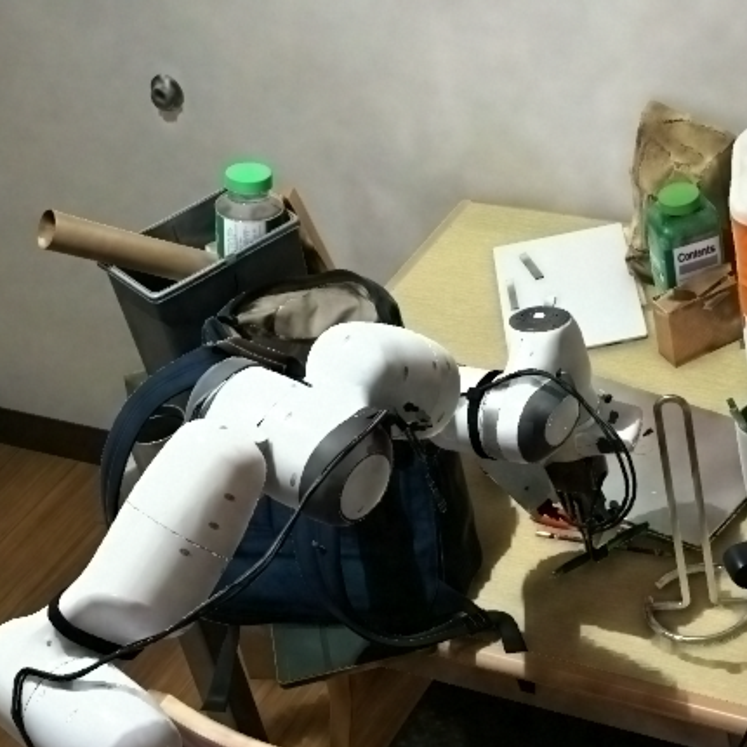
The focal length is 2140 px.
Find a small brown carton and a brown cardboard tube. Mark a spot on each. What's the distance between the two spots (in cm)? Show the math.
Small brown carton: at (694, 327), depth ~ 286.5 cm
Brown cardboard tube: at (122, 245), depth ~ 264.1 cm
Offset across the image ~ 73.2 cm
Depth offset = 286.5 - 264.1 = 22.4 cm
Straight-line distance = sqrt(offset across the image**2 + depth offset**2) = sqrt(73.2**2 + 22.4**2) = 76.6 cm
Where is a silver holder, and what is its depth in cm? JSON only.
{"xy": [659, 402], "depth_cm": 232.5}
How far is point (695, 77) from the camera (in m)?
2.954
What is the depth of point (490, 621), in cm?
253.9
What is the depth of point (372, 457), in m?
1.988
